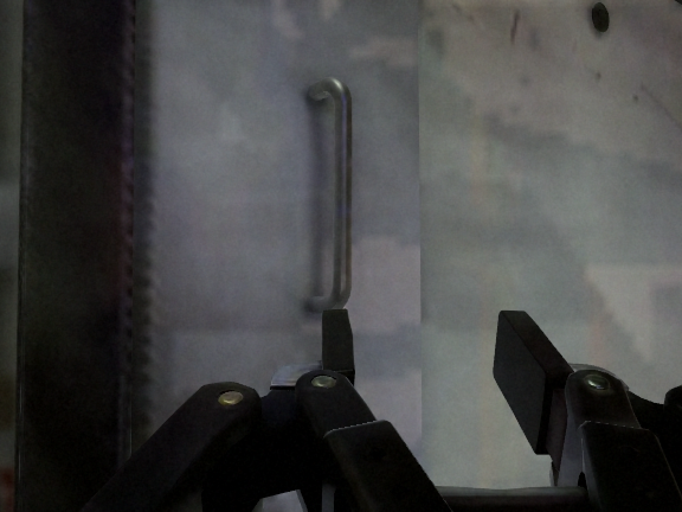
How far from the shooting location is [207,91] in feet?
0.846

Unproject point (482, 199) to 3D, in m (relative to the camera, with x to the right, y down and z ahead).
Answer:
(0.088, -0.035, 0.374)

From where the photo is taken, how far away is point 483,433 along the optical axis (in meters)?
0.369

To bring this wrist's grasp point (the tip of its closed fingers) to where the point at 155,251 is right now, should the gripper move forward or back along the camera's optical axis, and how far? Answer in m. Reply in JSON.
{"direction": "forward", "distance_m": 0.070}

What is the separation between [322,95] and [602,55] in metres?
0.298

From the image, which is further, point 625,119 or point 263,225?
point 625,119

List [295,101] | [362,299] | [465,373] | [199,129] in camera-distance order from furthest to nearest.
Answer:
[465,373] → [362,299] → [295,101] → [199,129]

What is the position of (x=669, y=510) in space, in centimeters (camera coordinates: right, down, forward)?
(4.6, 3.5, 8.4)

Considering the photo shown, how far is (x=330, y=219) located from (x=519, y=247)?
0.159m

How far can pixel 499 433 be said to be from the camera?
1.241 ft

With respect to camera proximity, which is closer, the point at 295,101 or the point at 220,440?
the point at 220,440

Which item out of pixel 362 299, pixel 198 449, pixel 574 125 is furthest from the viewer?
pixel 574 125

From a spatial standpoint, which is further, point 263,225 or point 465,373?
point 465,373

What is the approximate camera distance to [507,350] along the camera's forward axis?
159mm

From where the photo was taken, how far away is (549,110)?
0.423 m

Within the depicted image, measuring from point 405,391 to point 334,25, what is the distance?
0.643 feet

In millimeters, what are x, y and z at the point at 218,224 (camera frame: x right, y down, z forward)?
(-54, -14, 259)

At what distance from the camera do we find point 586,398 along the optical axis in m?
0.118

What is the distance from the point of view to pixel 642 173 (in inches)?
19.89

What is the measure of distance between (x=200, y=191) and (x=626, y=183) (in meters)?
0.376

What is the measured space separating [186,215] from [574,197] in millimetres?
305

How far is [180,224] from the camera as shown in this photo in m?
0.248

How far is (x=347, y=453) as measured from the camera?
9.3 cm

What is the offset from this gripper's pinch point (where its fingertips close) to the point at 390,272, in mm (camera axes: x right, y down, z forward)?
(4, -15, 149)

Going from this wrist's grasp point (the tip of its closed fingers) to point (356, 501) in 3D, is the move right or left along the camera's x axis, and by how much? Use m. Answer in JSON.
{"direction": "left", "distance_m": 0.020}

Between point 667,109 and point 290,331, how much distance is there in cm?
43.9

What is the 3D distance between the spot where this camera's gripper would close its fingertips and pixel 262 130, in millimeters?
144
